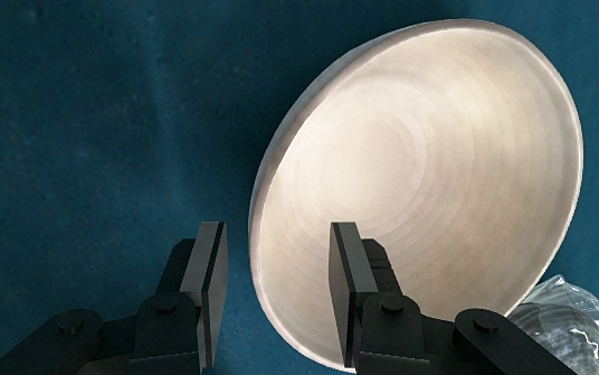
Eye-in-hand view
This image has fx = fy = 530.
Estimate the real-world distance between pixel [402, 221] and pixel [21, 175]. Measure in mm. 144
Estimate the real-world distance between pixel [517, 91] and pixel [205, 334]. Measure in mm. 130
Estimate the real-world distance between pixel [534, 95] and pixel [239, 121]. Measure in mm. 100
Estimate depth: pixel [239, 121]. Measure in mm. 192
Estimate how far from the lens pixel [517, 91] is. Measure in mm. 182
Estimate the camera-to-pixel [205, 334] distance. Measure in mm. 126
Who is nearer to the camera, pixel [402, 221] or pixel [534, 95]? pixel [534, 95]
